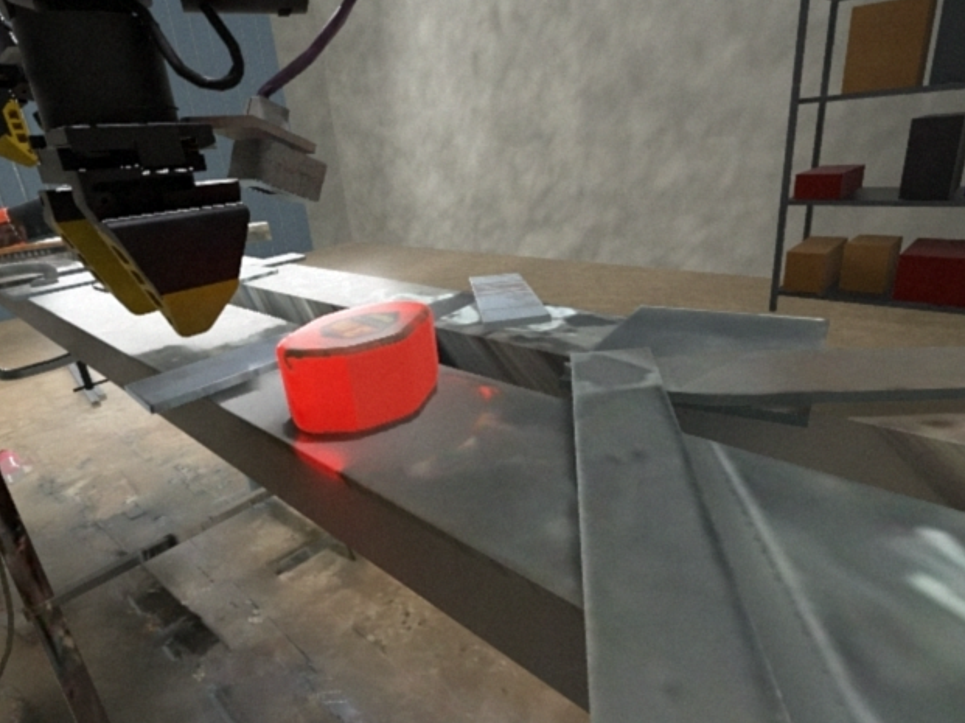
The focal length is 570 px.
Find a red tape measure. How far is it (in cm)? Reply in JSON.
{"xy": [372, 358], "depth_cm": 22.8}
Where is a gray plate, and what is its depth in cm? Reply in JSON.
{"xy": [218, 377], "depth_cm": 30.0}
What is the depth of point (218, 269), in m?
0.265
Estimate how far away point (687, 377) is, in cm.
23.7
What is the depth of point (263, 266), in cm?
59.7
